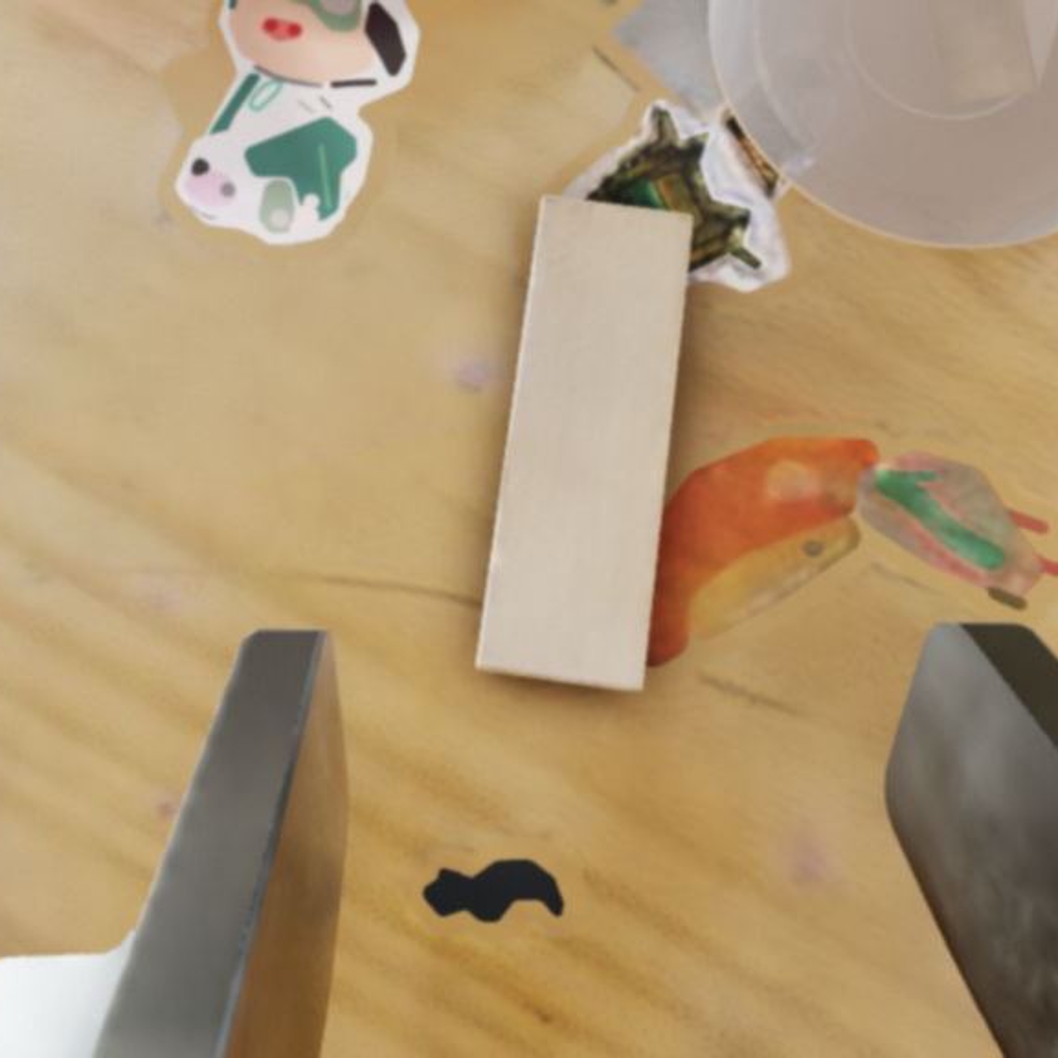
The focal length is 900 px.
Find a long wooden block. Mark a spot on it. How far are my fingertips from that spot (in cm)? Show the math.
Where the fingertips would meet: at (625, 695), depth ≈ 7.9 cm
Long wooden block: at (610, 338), depth ≈ 13.9 cm
Forward = object depth − fingertip depth = 13.9 − 7.9 = 6.0 cm
Right of the fingertips ≈ 0.8 cm
Down from the fingertips ≈ -4.4 cm
Straight-line distance = √(forward² + right² + down²) = √(6.0² + 0.8² + (-4.4)²) = 7.5 cm
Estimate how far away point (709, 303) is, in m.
0.155
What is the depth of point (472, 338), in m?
0.154
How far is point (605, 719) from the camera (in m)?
0.143
